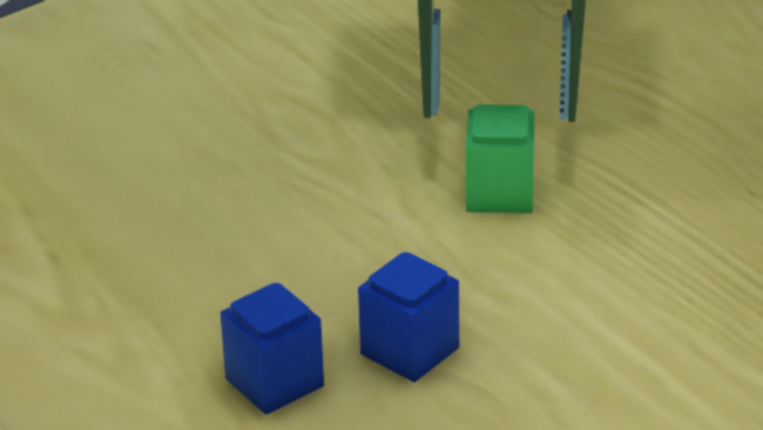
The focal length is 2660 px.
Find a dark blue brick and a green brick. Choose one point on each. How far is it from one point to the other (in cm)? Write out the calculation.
Dark blue brick: pixel (285, 330), depth ~ 115.8 cm
Green brick: pixel (490, 125), depth ~ 126.7 cm
Difference across the image ~ 13.6 cm
Depth difference = 126.7 - 115.8 = 10.9 cm
Straight-line distance = sqrt(difference across the image**2 + depth difference**2) = sqrt(13.6**2 + 10.9**2) = 17.4 cm
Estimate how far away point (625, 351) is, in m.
1.198
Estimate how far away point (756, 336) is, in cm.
120.2
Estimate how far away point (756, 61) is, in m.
1.379
